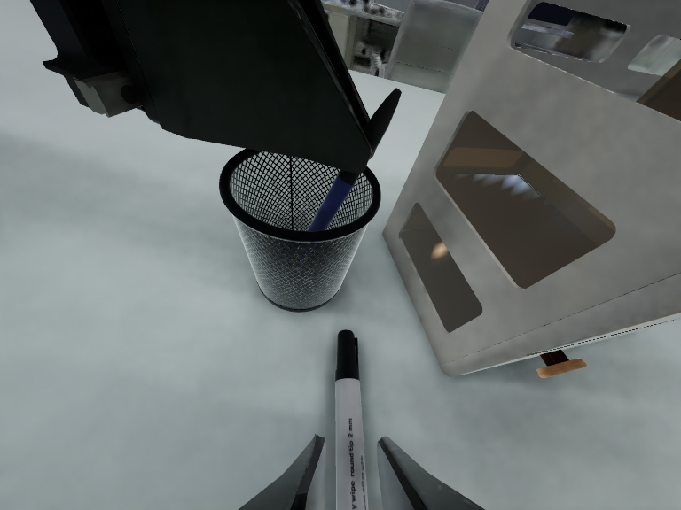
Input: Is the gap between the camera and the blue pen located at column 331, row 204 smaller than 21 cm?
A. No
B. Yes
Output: B
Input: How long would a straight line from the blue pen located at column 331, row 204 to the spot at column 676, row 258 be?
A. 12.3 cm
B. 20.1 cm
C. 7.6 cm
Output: A
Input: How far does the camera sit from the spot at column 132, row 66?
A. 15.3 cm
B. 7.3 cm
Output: B
